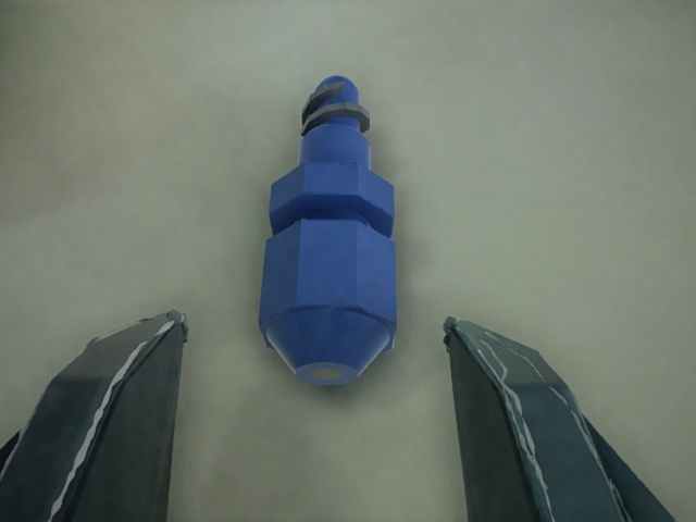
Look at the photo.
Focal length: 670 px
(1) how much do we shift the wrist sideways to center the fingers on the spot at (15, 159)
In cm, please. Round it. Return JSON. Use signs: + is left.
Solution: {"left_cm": 7}
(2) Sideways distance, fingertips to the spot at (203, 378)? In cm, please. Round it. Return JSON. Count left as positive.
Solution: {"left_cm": 2}
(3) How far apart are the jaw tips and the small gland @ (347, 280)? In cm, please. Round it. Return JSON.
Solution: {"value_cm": 1}
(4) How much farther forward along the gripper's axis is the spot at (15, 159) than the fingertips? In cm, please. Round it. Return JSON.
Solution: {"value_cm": 5}
